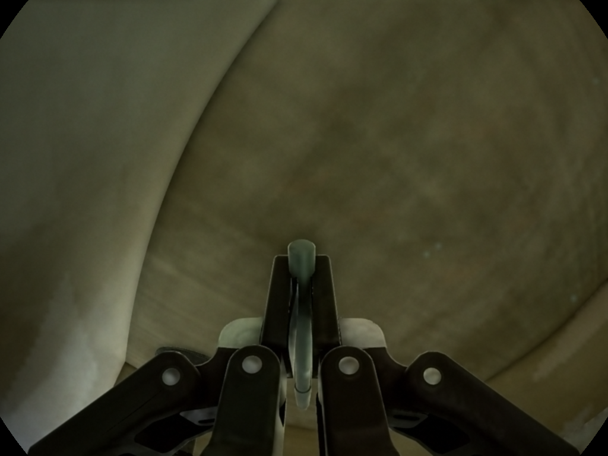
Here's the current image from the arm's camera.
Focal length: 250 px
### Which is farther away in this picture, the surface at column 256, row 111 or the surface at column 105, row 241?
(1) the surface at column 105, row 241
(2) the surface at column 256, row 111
2

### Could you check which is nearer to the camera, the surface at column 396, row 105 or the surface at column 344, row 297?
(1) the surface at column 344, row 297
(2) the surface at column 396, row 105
2

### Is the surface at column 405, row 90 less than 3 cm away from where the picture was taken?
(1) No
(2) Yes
1

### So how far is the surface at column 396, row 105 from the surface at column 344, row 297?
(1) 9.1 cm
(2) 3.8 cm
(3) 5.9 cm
1

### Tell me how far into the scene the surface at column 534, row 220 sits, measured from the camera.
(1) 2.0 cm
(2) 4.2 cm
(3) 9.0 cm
3

